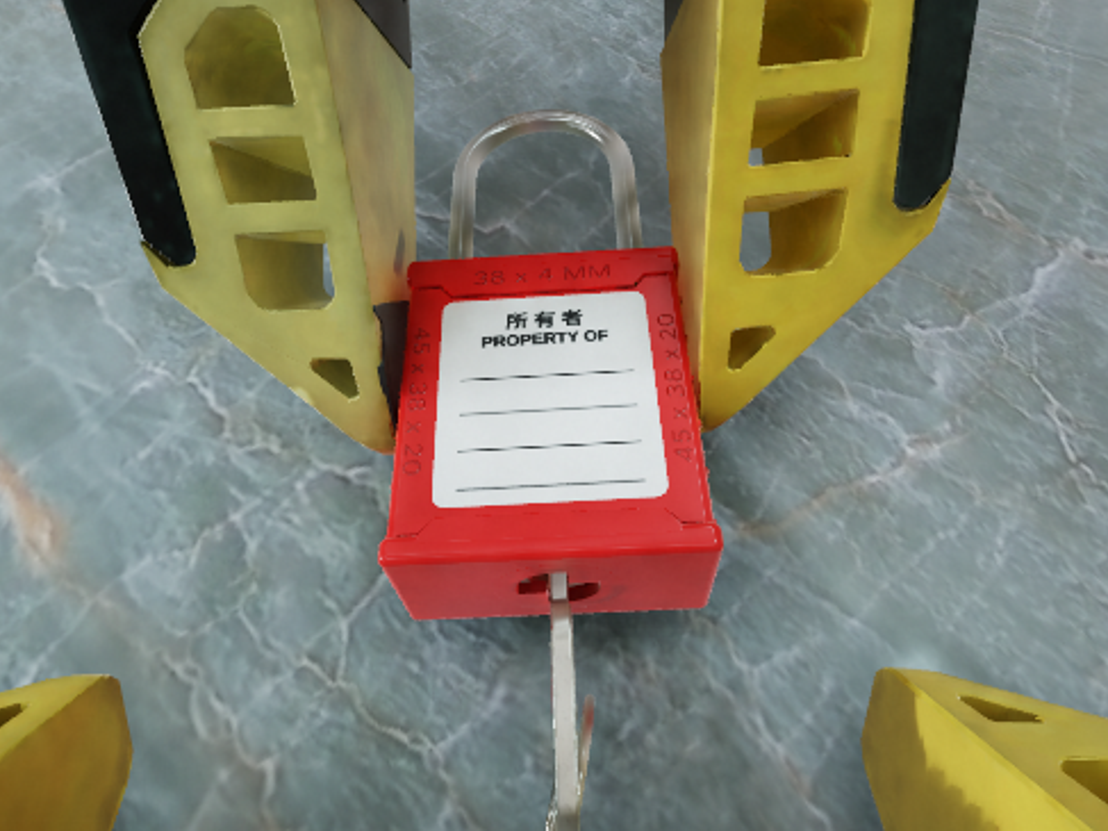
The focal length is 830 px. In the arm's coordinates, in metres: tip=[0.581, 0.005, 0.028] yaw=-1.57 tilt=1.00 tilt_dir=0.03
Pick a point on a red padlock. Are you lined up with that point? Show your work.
Red padlock: pixel (585, 406)
Where the gripper would land if lowered straight down: (515, 745)
Error right in the picture ≈ 0.010 m
Error up in the picture ≈ 0.031 m
Picture right, in the arm's axes = (cos(yaw), sin(yaw)) = (cos(-1.57), sin(-1.57)) = (0.001, -1.000)
Picture up, in the arm's axes = (-sin(yaw), cos(yaw)) = (1.000, 0.001)
Move = error right × picture right + error up × picture up = 0.010 × (0.001, -1.000) + 0.031 × (1.000, 0.001) = (0.031, -0.010) m
New position = tip + move = (0.581, 0.005) + (0.031, -0.010) = (0.612, -0.005) m
Distance to move = √(0.031² + (-0.010)²) = 0.033 m
Lined up (within 0.02 m)? 0.033 ≥ 0.02, so no
